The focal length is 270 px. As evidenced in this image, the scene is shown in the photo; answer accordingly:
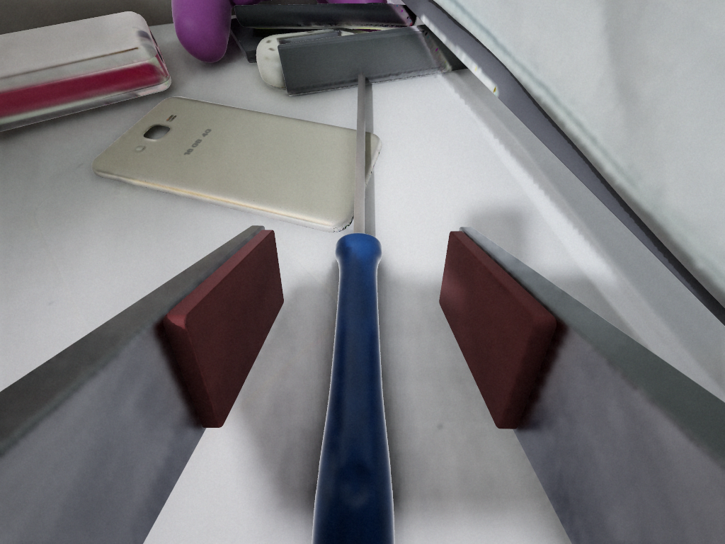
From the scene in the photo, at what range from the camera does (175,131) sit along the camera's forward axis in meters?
0.16

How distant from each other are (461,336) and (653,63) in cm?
8.2

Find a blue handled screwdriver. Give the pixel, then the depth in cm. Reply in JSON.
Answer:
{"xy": [364, 441], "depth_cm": 7.3}

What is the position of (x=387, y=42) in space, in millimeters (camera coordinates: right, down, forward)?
(16, -150, 178)

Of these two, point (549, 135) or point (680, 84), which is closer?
point (680, 84)

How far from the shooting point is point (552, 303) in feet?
0.13

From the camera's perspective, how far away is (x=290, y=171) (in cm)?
14.7

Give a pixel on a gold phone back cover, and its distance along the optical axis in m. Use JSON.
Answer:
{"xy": [235, 149], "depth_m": 0.156}

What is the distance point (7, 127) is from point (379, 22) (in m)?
0.24

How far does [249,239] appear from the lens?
0.07 m

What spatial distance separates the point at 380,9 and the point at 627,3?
0.550 ft

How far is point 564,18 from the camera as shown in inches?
3.29

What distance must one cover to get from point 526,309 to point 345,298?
0.06 metres

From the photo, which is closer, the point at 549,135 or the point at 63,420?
the point at 63,420

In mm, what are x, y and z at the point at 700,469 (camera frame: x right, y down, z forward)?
(26, 15, 21)

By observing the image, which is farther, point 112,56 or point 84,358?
point 112,56

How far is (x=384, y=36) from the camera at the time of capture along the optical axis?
17.5cm

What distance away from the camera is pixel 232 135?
0.530ft

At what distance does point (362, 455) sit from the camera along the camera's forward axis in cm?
7.1
